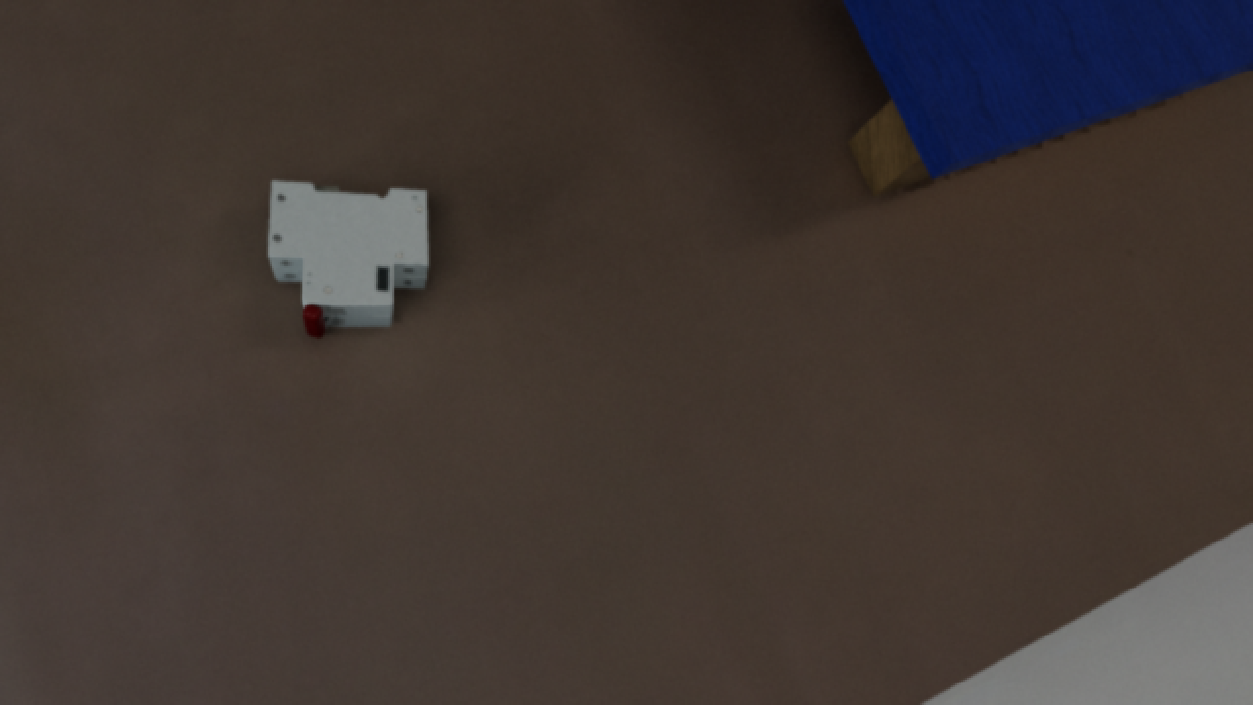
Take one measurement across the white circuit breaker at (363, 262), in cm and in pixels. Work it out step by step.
True size ≈ 7.6 cm
Edges: (268, 257), (428, 266)
Size in pixels = √((428 − 268)² + (266 − 257)²) = 160 px
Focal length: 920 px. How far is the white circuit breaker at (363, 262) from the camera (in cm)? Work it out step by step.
Depth = focal length × true size ÷ size in pixels = 920 × 7.6 ÷ 160 = 43.7 cm
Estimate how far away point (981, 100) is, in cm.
50.6
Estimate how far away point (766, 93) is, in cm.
59.2
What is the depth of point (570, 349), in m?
0.513
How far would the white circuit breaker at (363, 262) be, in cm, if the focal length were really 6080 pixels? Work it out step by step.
Depth = focal length × true size ÷ size in pixels = 6080 × 7.6 ÷ 160 = 288.8 cm
